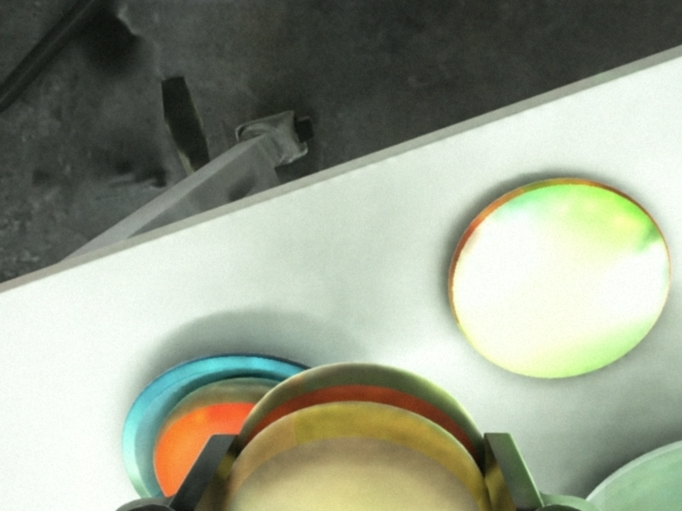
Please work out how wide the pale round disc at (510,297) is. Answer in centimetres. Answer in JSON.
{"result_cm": 7.1}

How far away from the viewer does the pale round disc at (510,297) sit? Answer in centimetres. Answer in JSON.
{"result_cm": 19.5}

